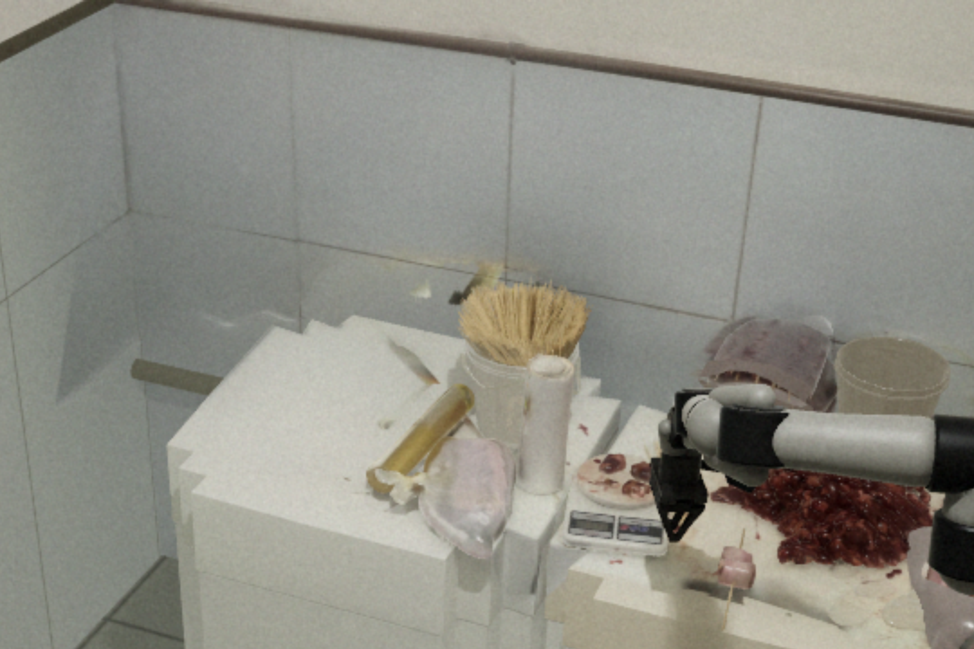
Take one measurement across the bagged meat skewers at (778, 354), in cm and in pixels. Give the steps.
Real span ≈ 17.0 cm
Edge pixels: (723, 343), (823, 364)
Span in pixels = √((823 - 723)² + (364 - 343)²) = 102 px
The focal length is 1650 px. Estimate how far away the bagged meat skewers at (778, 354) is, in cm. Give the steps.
Distance from the camera = focal length · real span / span in pixels = 1650 · 17.0 / 102 = 275.0 cm
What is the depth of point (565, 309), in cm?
277.7
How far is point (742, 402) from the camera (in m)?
1.909
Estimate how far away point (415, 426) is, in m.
2.754
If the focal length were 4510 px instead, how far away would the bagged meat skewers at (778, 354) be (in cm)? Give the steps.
Distance from the camera = focal length · real span / span in pixels = 4510 · 17.0 / 102 = 751.7 cm
